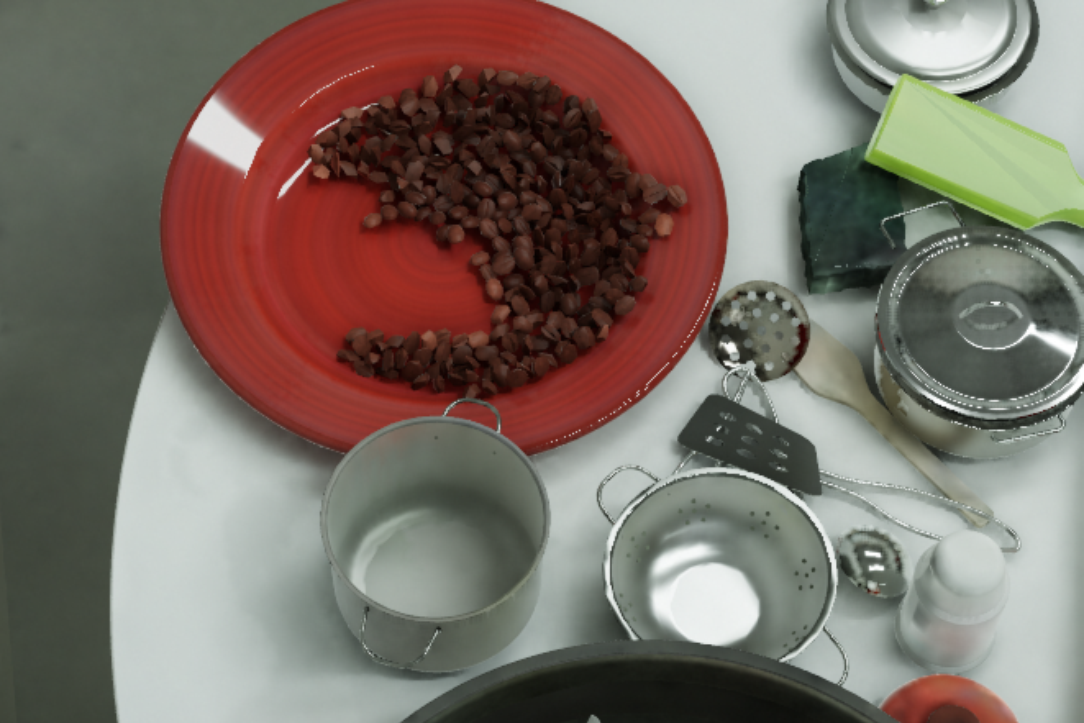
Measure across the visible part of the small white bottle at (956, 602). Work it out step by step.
Actual span: about 3.9 cm
Edges: (908, 586), (1000, 617)
Span in pixels = sqrt((1000 - 908)^2 + (617 - 586)^2) = 97 px
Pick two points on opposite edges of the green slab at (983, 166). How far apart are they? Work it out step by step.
Actual span: about 4.4 cm
Edges: (967, 204), (1005, 118)
Span in pixels = sqrt((1005 - 967)^2 + (204 - 118)^2) = 94 px
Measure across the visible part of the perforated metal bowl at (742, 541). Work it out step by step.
Actual span: about 9.7 cm
Edges: (608, 536), (836, 588)
Span in pixels = sqrt((836 - 608)^2 + (588 - 536)^2) = 234 px
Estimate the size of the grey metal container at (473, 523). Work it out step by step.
Actual span: about 10.8 cm
Edges: (395, 423), (485, 662)
Span in pixels = sqrt((485 - 395)^2 + (662 - 423)^2) = 255 px
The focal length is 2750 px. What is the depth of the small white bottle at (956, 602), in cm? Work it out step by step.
Distance from the camera = focal length * actual span / span in pixels = 2750 * 3.9 / 97 = 110.6 cm
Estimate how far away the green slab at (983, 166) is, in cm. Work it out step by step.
Distance from the camera = focal length * actual span / span in pixels = 2750 * 4.4 / 94 = 128.7 cm
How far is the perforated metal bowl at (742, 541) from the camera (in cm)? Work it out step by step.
Distance from the camera = focal length * actual span / span in pixels = 2750 * 9.7 / 234 = 114.0 cm
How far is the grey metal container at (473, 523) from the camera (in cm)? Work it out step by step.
Distance from the camera = focal length * actual span / span in pixels = 2750 * 10.8 / 255 = 116.5 cm
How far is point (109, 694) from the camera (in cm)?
195.5
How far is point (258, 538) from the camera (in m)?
1.208
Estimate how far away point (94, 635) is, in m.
1.977
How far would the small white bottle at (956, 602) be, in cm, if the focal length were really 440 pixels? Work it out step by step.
Distance from the camera = focal length * actual span / span in pixels = 440 * 3.9 / 97 = 17.7 cm
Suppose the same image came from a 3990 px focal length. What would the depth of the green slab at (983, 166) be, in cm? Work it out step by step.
Distance from the camera = focal length * actual span / span in pixels = 3990 * 4.4 / 94 = 186.8 cm
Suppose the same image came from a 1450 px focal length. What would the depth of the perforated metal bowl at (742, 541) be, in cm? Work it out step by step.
Distance from the camera = focal length * actual span / span in pixels = 1450 * 9.7 / 234 = 60.1 cm
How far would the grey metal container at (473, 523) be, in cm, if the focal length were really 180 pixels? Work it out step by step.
Distance from the camera = focal length * actual span / span in pixels = 180 * 10.8 / 255 = 7.6 cm
